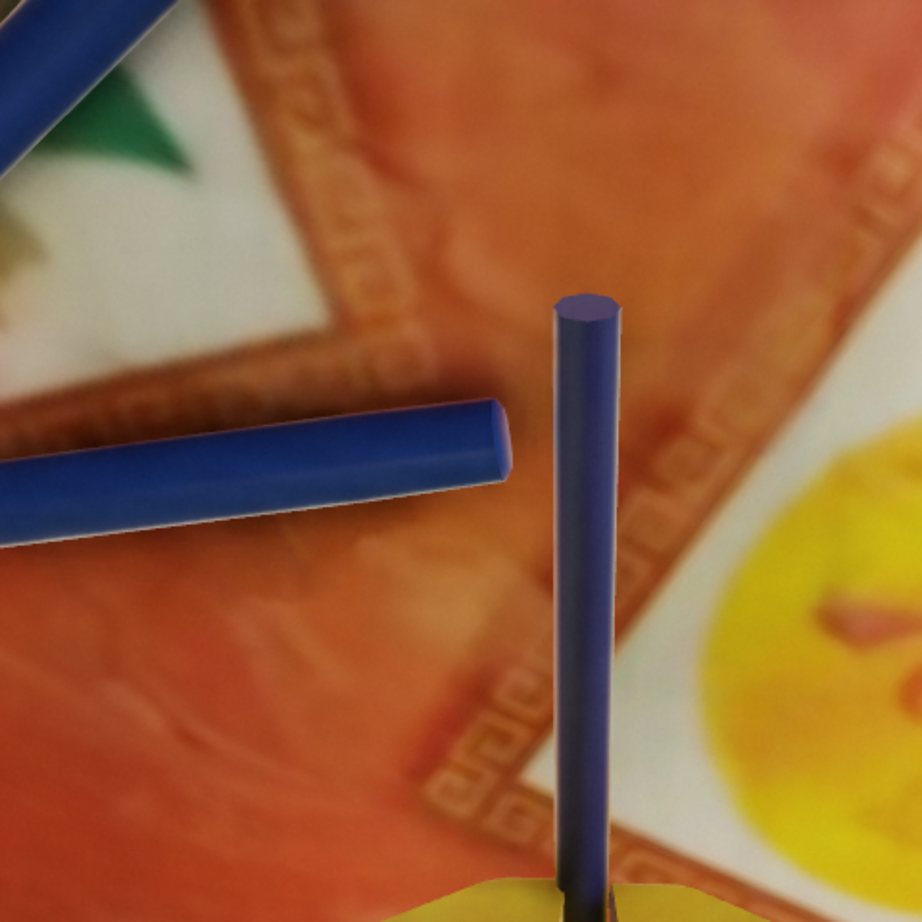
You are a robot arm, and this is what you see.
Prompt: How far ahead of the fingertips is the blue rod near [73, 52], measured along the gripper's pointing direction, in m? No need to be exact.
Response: ~0.03 m

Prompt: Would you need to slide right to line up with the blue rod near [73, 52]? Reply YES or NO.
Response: NO

